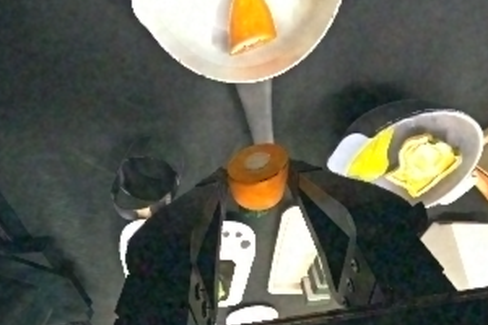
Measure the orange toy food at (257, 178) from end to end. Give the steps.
True size ≈ 4.6 cm
Edge pixels: (257, 145), (257, 217)
Size in the image = 217 - 145 = 72 px
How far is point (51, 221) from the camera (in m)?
0.277
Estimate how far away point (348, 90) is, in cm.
21.7
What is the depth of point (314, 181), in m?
0.105
